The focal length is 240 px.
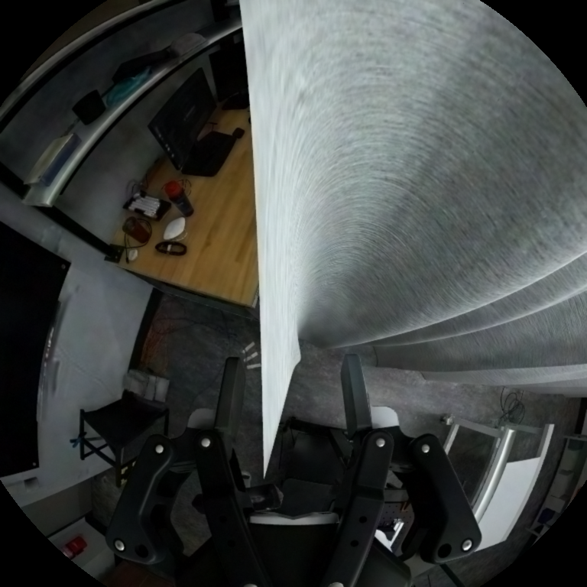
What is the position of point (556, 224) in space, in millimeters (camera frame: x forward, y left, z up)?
(64, -132, 35)

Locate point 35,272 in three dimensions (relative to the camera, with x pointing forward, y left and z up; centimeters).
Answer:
(58.9, 109.9, 9.0)

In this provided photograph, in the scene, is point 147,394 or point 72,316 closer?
point 72,316

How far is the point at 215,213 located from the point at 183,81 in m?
1.085

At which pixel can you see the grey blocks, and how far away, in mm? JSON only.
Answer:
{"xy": [162, 388], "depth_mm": 1534}

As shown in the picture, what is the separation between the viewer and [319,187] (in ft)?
0.431

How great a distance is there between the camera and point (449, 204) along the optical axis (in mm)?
130

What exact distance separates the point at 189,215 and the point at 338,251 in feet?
3.348

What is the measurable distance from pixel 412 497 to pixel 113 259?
4.624 feet

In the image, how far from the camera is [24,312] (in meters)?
0.552

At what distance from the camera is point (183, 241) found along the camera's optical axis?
40.72 inches

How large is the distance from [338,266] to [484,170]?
0.238m

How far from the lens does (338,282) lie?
0.387 metres

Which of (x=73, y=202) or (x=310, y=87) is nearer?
(x=310, y=87)

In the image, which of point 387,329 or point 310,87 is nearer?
point 310,87

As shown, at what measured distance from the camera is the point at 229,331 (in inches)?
65.54

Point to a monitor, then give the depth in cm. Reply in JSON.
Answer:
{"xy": [177, 140], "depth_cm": 88.2}

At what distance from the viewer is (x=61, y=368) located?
0.818m

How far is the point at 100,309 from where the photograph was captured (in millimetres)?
1103
